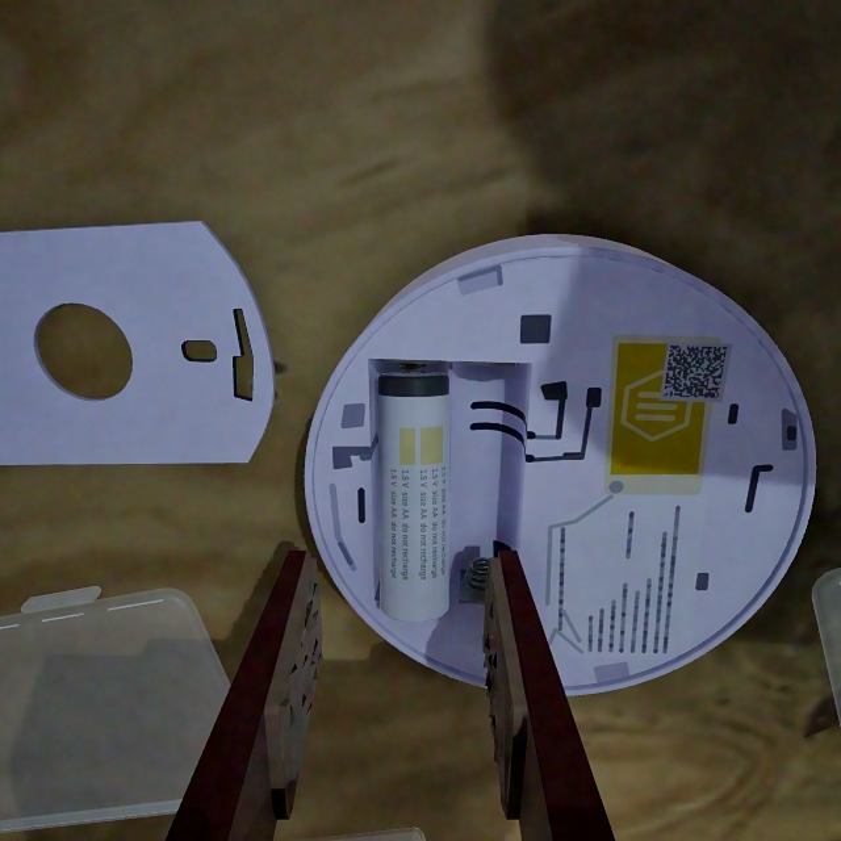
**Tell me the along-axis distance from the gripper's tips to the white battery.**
The fingertips would draw even with the white battery after a forward move of 0.3 in.

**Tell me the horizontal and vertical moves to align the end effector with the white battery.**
The end effector points straight at the white battery after shifting 0.1 in to the right and 1.2 in up.

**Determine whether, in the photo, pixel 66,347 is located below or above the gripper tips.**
In the photo, pixel 66,347 is above the gripper tips.

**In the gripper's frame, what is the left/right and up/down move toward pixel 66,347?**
To center pixel 66,347 on the tool axis, the gripper moves 3.4 in to the left and 1.4 in up.

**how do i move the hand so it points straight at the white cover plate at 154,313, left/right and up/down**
The end effector points straight at the white cover plate after shifting 2.4 in to the left and 1.8 in up.

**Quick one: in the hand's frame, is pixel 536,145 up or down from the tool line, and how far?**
In tool coordinates, the vertical delta from the gripper's pointing axis to pixel 536,145 is 3.3 in up.

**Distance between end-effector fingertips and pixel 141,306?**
The separation between the fingertips and pixel 141,306 measures 3.7 in.

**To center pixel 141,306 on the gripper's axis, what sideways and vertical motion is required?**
In the end effector's frame, pointing the fingers straight at pixel 141,306 calls for a shift of 2.5 in to the left and 1.9 in up.

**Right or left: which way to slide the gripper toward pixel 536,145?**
To line up with pixel 536,145, the gripper must shift right.

